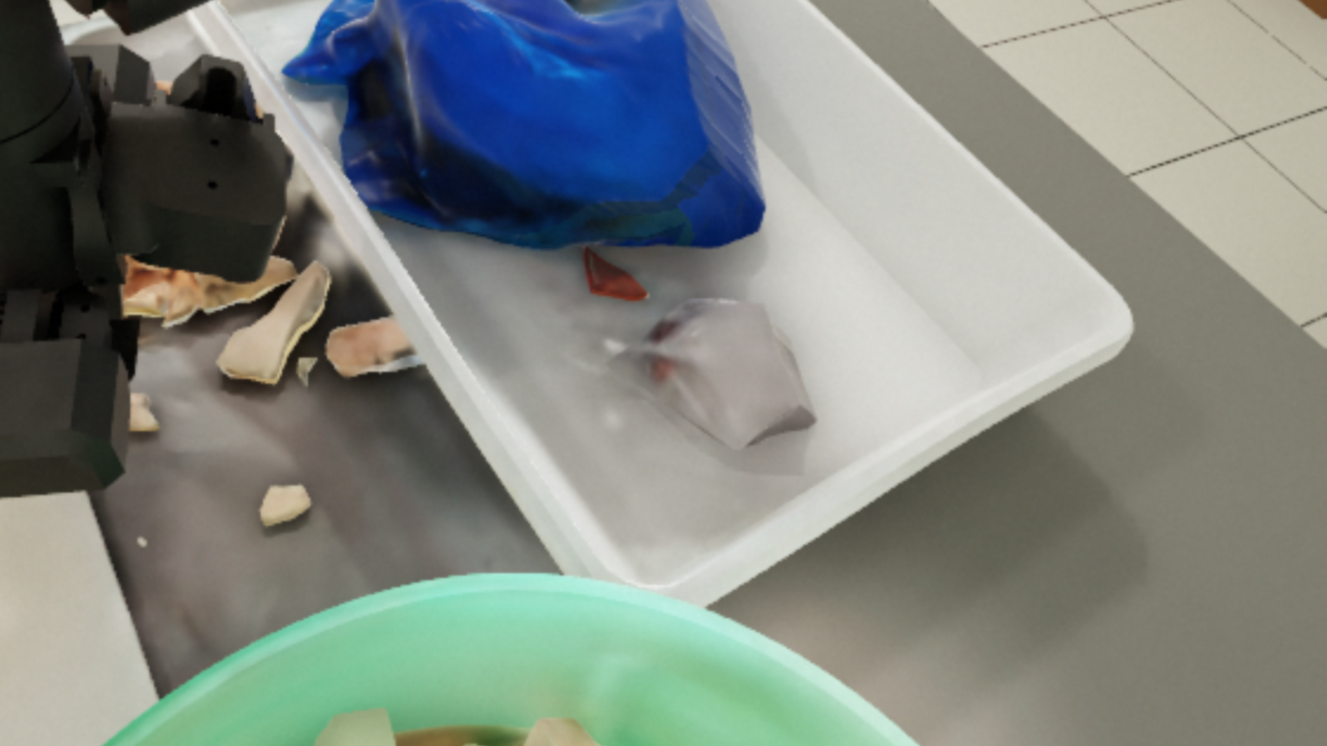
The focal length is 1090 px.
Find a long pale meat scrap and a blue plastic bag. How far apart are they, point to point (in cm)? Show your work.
Long pale meat scrap: at (271, 346), depth ≈ 49.0 cm
Blue plastic bag: at (456, 48), depth ≈ 49.4 cm
Gap across the image ≈ 15.9 cm
Depth gap = 49.4 − 49.0 = 0.4 cm
Total distance = √(gap across the image² + depth gap²) = √(15.9² + 0.4²) = 15.9 cm
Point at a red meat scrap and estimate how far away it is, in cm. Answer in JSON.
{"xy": [619, 280], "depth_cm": 55.2}
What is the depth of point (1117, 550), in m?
0.524
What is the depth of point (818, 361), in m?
0.555
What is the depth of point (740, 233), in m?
0.595
